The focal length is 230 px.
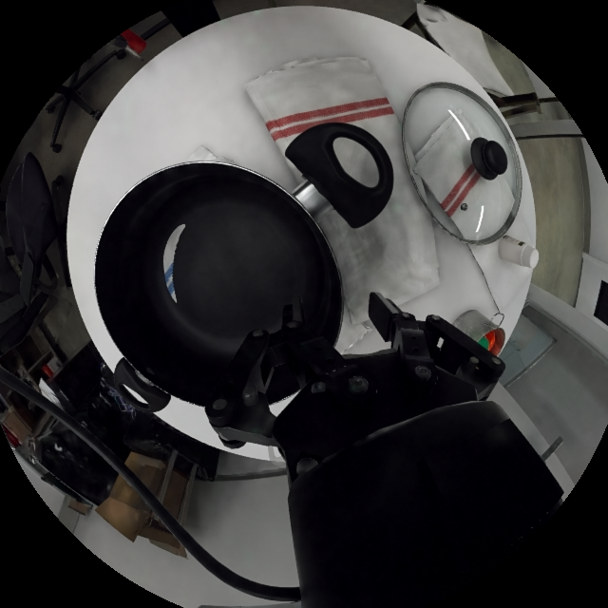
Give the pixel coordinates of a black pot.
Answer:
[268,234]

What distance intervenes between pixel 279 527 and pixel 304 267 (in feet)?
3.27

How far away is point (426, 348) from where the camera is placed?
0.289 ft

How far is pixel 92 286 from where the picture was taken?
257 millimetres

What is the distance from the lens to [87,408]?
2.461 feet

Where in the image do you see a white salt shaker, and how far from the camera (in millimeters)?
(514, 250), 228 millimeters

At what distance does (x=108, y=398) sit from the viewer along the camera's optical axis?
0.93 m

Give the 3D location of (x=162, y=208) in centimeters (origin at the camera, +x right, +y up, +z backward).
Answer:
(-16.0, 10.8, -20.4)

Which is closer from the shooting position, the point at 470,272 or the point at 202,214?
the point at 202,214

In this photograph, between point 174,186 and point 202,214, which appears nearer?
point 174,186

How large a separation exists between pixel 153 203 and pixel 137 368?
179mm

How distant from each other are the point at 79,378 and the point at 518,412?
2110mm

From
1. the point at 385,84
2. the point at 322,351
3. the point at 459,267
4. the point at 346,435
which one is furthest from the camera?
the point at 459,267

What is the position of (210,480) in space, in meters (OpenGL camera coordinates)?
(-0.430, -0.811, -0.749)

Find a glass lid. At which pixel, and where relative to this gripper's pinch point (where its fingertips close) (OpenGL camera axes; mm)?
(464, 192), offset (173, 138, -32)

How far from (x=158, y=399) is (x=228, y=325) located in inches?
5.42

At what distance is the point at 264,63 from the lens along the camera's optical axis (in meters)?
0.15

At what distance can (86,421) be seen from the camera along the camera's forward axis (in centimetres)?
70.1

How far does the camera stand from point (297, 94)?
0.564 feet

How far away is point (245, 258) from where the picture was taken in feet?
0.83

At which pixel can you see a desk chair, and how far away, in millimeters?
[62, 233], 649 millimeters
